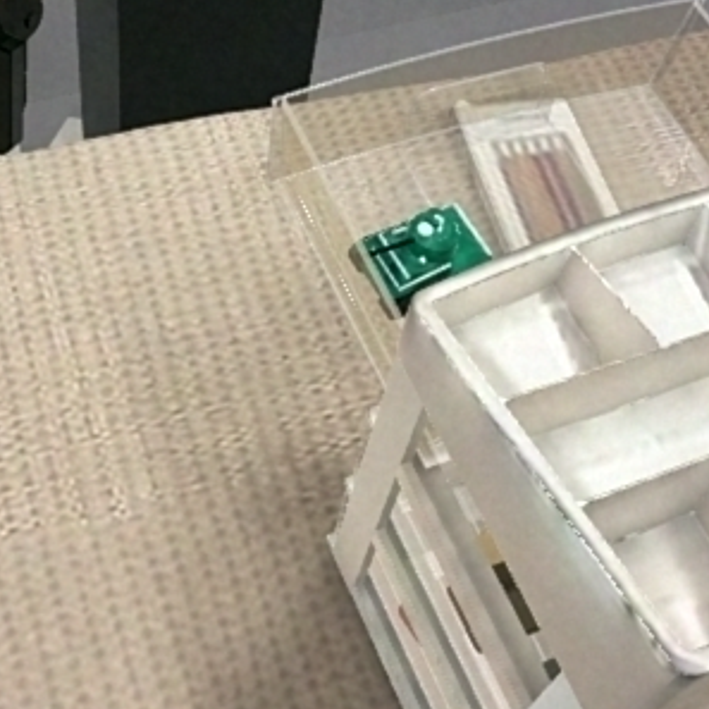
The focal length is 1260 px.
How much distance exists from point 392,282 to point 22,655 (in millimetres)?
228

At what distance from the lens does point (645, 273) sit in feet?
1.504

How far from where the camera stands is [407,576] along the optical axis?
50.9 centimetres

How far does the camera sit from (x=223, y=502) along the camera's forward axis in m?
0.593

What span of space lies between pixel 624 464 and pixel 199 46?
0.516 m

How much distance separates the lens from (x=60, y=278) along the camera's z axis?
64.4cm

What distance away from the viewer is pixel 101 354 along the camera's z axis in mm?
624

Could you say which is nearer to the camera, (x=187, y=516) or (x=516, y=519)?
(x=516, y=519)

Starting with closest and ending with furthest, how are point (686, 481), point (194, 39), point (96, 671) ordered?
point (686, 481) < point (96, 671) < point (194, 39)

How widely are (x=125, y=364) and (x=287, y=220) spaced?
0.411ft

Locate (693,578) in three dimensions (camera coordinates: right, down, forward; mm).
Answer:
(104, 69, 398)

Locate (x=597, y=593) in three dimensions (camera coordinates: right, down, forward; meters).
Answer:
(0.065, 0.064, 0.345)

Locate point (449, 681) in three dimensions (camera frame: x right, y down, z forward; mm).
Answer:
(36, 125, 489)

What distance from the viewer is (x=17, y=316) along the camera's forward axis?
24.77 inches

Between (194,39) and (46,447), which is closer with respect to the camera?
(46,447)

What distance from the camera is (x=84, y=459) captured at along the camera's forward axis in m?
0.594

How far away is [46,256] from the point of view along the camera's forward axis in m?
0.650

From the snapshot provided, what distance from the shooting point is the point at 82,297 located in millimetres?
640

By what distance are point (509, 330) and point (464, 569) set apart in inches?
3.38

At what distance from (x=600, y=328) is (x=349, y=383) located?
0.738 ft

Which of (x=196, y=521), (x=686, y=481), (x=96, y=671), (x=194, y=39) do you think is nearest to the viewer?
(x=686, y=481)

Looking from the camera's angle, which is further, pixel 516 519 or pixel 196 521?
pixel 196 521

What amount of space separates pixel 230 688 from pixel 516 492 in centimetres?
22.5
